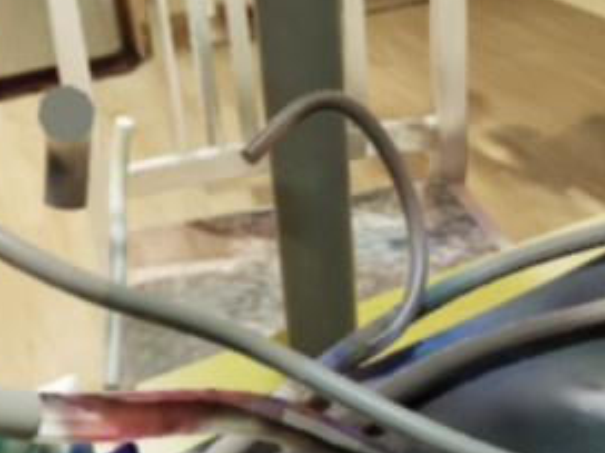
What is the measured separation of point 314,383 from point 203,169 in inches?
40.18

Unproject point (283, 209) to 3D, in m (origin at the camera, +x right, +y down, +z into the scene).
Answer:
(-0.006, -0.005, 0.296)

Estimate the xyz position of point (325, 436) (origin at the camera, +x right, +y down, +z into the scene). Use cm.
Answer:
(0.5, 4.3, 19.7)

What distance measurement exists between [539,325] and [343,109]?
0.077 meters

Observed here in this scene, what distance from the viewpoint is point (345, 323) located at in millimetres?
315

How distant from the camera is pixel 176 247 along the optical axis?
44.14 inches

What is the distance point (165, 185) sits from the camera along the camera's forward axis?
118.5 cm

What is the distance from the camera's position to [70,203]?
0.294 metres

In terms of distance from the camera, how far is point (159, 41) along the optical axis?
44.41 inches

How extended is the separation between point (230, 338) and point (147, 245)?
0.965 metres

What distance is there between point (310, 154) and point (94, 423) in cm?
12.8

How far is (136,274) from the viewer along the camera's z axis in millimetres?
1073

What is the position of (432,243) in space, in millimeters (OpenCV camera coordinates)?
(139, 19, 1089)

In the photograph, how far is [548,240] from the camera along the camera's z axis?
0.979ft

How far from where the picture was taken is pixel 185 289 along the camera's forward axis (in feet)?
3.400

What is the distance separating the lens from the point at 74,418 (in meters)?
0.173

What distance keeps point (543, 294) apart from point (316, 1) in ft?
0.355
